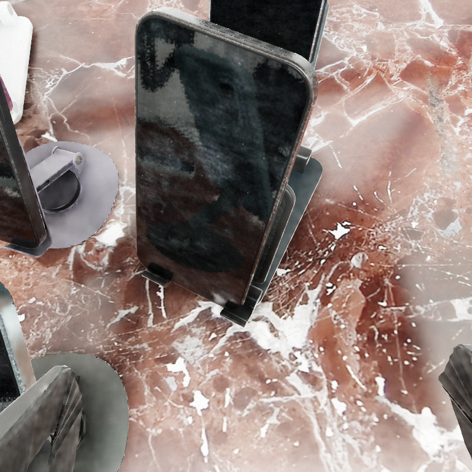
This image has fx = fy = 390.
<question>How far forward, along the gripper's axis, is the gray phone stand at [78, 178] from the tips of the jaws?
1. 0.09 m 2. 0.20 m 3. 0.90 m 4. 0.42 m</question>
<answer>2</answer>
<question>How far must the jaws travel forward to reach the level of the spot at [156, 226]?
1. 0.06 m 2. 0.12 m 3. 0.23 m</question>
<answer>2</answer>
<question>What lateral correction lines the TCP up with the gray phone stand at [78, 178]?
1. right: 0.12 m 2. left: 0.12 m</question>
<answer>2</answer>
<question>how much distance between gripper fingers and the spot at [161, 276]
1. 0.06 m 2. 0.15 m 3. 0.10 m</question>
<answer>2</answer>
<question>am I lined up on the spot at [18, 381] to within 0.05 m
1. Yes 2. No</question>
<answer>2</answer>
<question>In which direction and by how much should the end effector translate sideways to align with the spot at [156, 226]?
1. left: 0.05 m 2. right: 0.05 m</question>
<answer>1</answer>
